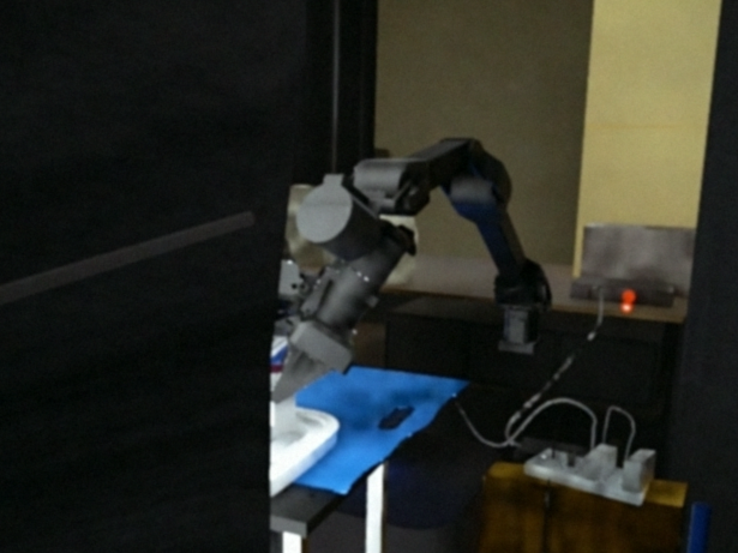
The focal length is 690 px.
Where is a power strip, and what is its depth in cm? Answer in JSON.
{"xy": [593, 473], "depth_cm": 126.1}
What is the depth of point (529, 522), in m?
1.32
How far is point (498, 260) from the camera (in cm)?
106.7
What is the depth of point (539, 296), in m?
1.13
